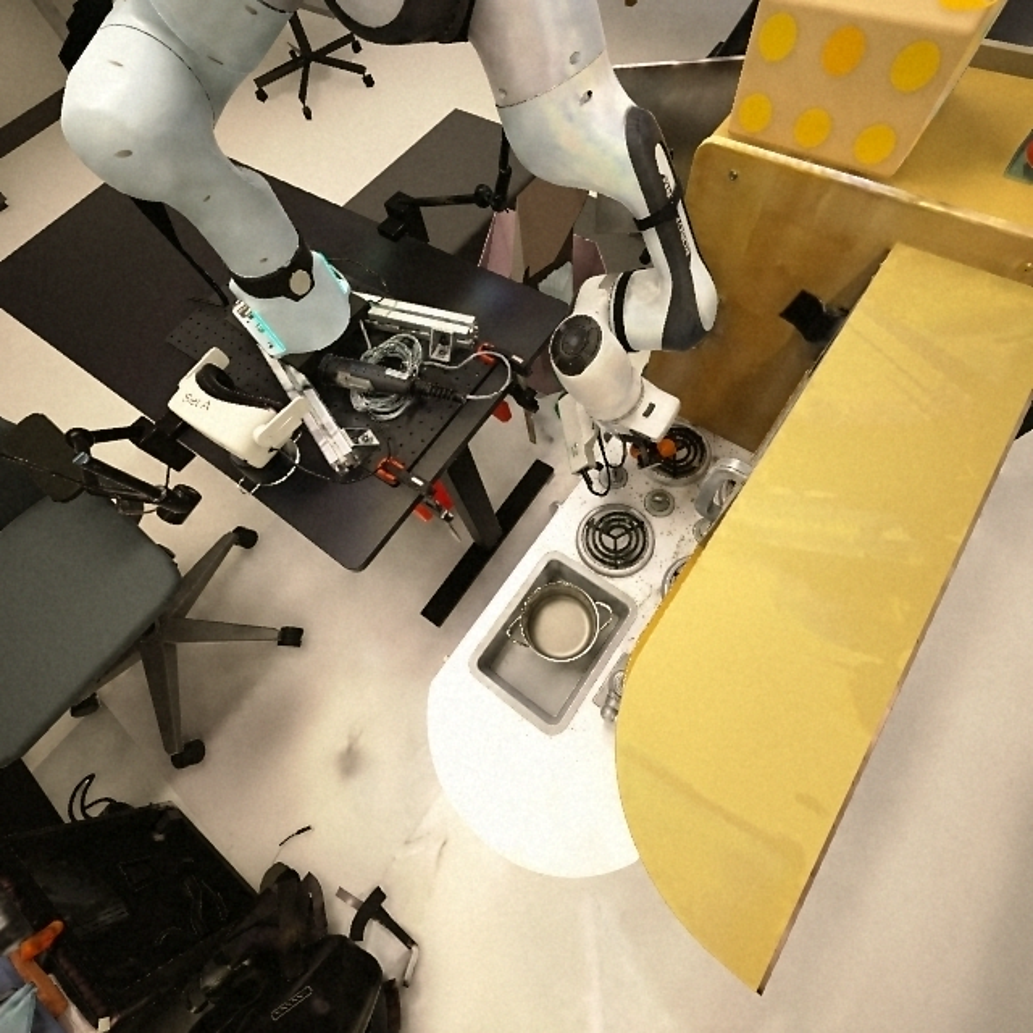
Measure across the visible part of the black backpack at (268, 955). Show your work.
True span ≈ 16.2 cm
Edges: (231, 928), (296, 975)
Apparent span = √((296 - 231)² + (975 - 928)²) = 80 px
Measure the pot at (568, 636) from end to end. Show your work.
True span ≈ 13.0 cm
Edges: (526, 601), (592, 645)
Apparent span = √((592 - 526)² + (645 - 601)²) = 79 px
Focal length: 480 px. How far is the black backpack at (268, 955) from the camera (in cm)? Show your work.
Depth = focal length · true span / apparent span = 480 · 16.2 / 80 = 97.2 cm
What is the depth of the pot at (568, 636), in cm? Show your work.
Depth = focal length · true span / apparent span = 480 · 13.0 / 79 = 79.0 cm
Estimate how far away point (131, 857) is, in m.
1.12
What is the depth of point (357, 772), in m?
1.26
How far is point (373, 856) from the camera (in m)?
1.18
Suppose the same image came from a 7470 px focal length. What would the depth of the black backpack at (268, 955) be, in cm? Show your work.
Depth = focal length · true span / apparent span = 7470 · 16.2 / 80 = 1512.7 cm
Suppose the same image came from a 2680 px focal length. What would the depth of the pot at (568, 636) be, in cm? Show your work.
Depth = focal length · true span / apparent span = 2680 · 13.0 / 79 = 441.0 cm
